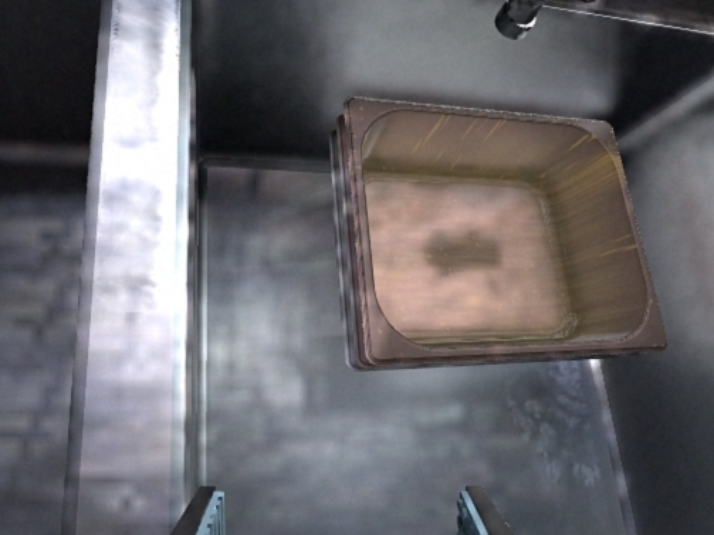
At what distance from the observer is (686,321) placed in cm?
54.8

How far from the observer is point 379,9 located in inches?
15.34

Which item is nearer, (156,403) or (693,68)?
(156,403)

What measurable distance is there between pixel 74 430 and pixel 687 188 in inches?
23.82

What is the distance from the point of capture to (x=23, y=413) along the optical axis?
45.3cm

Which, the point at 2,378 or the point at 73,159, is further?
the point at 73,159

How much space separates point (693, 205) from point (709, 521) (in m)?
0.326

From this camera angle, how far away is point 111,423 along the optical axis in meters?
0.231

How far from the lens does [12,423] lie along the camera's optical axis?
448mm

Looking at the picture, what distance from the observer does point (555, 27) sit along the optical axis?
0.431 meters

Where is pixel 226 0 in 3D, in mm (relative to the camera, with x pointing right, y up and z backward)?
(-99, 201, -365)

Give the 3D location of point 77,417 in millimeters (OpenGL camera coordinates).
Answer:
(-134, -72, -227)

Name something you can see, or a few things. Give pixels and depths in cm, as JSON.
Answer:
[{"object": "brownish rectangular container", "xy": [470, 270], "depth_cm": 57.2}]

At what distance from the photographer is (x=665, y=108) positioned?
567mm

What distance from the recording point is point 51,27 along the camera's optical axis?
37.1cm

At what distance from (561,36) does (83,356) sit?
450 millimetres

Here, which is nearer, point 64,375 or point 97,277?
point 97,277

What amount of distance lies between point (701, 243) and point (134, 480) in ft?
1.864
